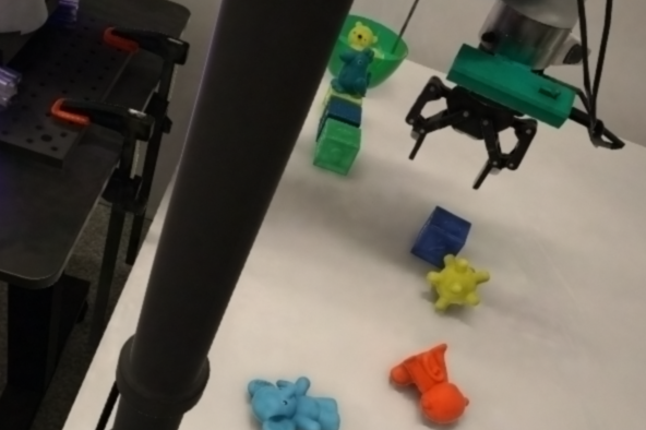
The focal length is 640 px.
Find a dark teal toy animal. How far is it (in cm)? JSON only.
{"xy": [356, 75], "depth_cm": 99.6}
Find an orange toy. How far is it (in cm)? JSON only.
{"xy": [450, 403], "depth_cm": 67.5}
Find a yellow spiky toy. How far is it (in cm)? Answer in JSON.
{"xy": [453, 279], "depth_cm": 79.2}
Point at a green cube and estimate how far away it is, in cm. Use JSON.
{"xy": [332, 139], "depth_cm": 92.3}
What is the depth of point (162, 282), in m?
0.175
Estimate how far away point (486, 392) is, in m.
0.748
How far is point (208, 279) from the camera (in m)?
0.168
